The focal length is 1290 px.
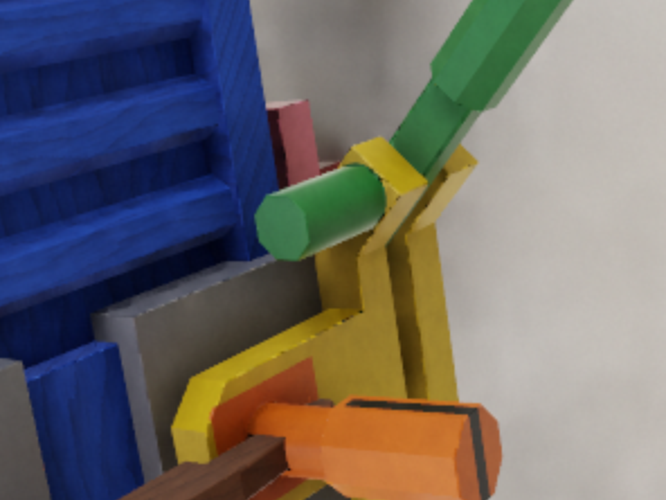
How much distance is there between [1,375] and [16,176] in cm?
3.8

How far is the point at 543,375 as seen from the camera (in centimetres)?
40.5

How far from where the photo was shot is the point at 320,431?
25.8 centimetres

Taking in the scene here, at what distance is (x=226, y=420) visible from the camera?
0.260 meters

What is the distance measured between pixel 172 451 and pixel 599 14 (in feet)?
0.586

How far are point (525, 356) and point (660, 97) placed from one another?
0.310 ft

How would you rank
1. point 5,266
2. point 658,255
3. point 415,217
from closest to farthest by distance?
point 5,266 < point 415,217 < point 658,255

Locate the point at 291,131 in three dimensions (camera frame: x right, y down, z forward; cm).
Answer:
(-1.1, -3.0, 32.8)

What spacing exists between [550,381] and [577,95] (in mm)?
91

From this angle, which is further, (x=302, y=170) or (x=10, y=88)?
(x=302, y=170)

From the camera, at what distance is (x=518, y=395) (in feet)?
1.356

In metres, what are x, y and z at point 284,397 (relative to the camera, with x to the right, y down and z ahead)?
(-0.010, 0.032, 0.275)

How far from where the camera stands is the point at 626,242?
375mm

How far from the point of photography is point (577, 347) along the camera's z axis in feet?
1.296

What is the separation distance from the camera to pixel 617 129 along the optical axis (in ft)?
1.205

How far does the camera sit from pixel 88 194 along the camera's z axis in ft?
0.865

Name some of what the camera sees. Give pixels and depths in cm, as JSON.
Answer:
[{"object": "lever", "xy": [487, 37], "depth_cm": 27.0}, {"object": "bracket", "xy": [361, 347], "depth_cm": 29.7}, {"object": "side lock", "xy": [421, 460], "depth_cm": 24.2}, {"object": "wedge", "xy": [210, 496], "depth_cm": 23.5}]

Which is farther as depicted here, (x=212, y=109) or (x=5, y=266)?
(x=212, y=109)
